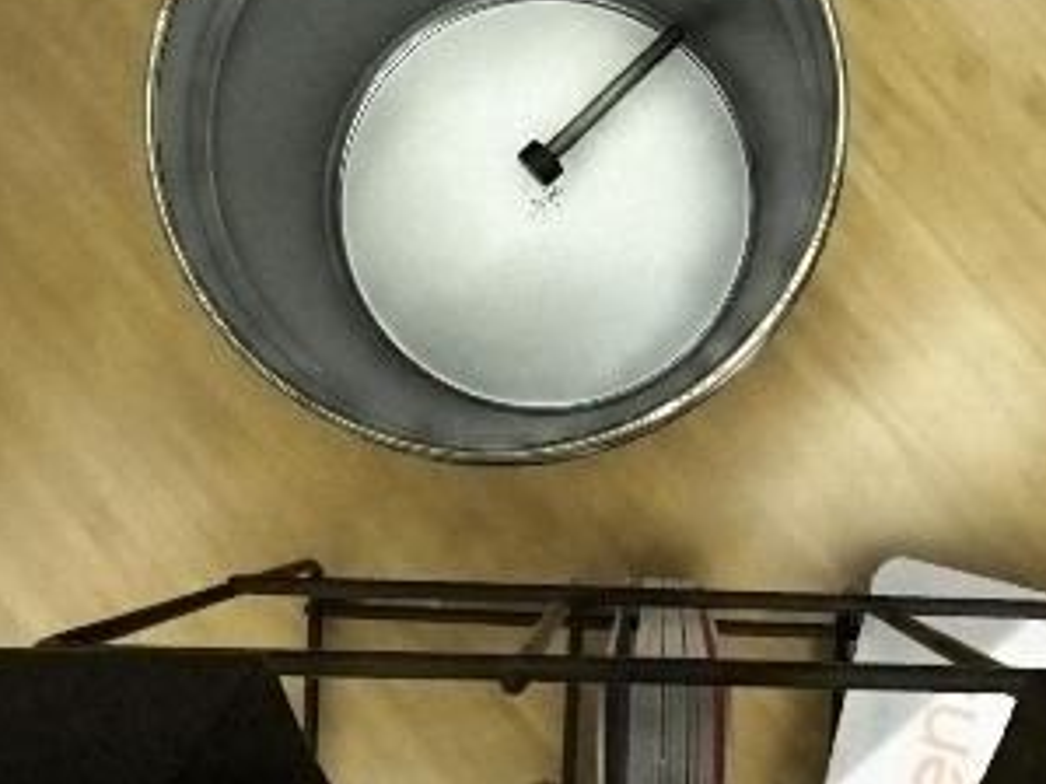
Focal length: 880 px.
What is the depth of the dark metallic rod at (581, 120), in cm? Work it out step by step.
Real size: about 4.8 cm
Opposite edges: (528, 174), (678, 24)
Size in pixels = sqrt((678 - 528)^2 + (174 - 24)^2) = 212 px
Depth = focal length * real size / size in pixels = 880 * 4.8 / 212 = 19.9 cm
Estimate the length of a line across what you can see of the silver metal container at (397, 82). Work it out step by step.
Real size: about 11.6 cm
Opposite edges: (143, 115), (849, 115)
Size in pixels = 849 - 143 = 706 px
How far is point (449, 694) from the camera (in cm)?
22.2
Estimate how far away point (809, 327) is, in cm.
22.4
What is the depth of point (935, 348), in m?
0.22
